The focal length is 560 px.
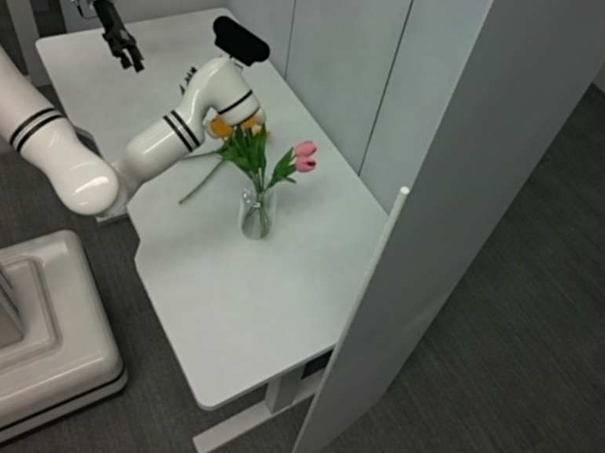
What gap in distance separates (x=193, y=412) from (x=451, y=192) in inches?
53.73

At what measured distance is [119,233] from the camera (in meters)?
2.167

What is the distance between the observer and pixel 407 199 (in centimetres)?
63.2

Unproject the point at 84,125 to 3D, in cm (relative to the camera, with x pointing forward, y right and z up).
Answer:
(147.5, -56.3, 26.4)

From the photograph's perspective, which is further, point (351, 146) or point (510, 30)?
point (351, 146)

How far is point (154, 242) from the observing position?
1.292 metres

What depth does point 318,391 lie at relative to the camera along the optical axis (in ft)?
3.645

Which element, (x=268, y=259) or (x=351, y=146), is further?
(x=351, y=146)

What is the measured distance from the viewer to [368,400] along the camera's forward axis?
1.709 meters

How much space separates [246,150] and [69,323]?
31.52 inches

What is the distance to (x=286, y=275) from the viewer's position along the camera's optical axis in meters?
1.284

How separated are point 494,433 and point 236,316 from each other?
1157 millimetres

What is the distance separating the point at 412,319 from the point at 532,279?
127.8 cm

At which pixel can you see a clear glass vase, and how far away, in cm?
[252,205], 122.3 cm

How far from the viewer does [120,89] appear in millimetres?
1571

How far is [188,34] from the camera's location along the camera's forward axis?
1755 millimetres

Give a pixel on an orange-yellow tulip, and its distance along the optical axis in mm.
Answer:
[217, 129], 1125 mm

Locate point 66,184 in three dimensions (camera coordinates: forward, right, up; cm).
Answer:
(66.6, -27.3, 5.0)

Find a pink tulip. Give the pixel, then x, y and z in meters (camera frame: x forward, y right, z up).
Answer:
(307, 146), at (1.119, 0.011, 0.162)

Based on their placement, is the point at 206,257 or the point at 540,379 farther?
the point at 540,379
